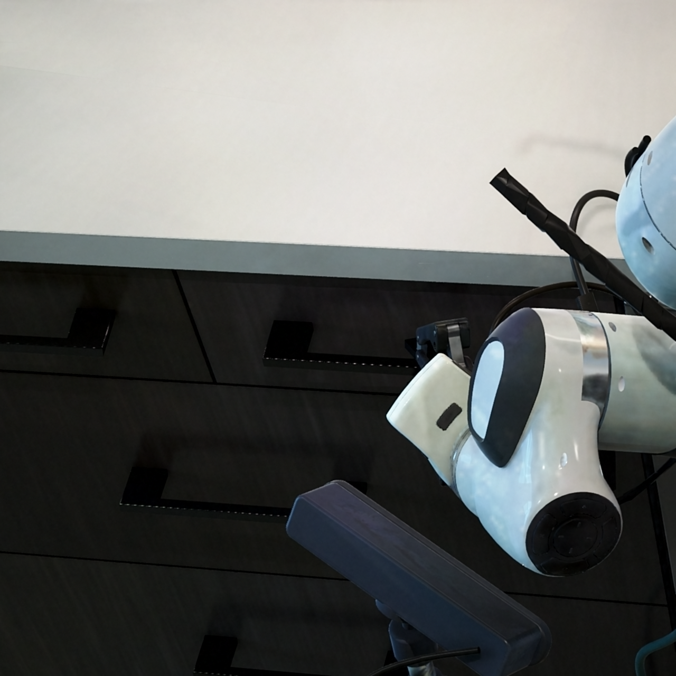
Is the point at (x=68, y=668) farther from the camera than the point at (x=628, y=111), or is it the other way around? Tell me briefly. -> That would be the point at (x=68, y=668).
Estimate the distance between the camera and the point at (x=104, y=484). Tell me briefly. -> The point at (x=104, y=484) sits about 2.50 m away.
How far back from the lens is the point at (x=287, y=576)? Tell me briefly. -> Roughly 2.56 m from the viewpoint.
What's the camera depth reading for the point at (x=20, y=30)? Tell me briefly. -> About 2.34 m from the camera.
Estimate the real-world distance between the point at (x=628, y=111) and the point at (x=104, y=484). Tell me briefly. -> It comes to 0.64 m.
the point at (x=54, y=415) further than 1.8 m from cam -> yep
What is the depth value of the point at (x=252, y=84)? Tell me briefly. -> Approximately 2.25 m.
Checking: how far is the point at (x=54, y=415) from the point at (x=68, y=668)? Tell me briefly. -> I get 0.46 m.
